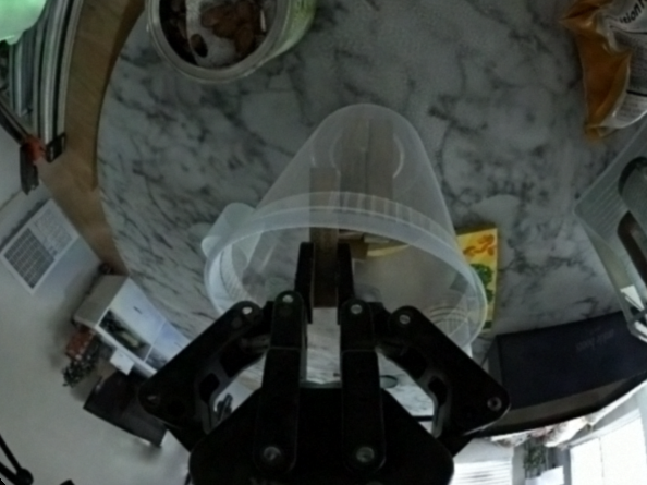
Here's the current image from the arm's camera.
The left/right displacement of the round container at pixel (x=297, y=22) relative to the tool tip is 1.4 cm left.
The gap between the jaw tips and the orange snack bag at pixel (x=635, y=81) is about 21.6 cm.
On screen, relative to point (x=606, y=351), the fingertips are higher.
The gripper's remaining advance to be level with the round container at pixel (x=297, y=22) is 5.5 cm.
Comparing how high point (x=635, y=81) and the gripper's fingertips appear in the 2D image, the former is higher.
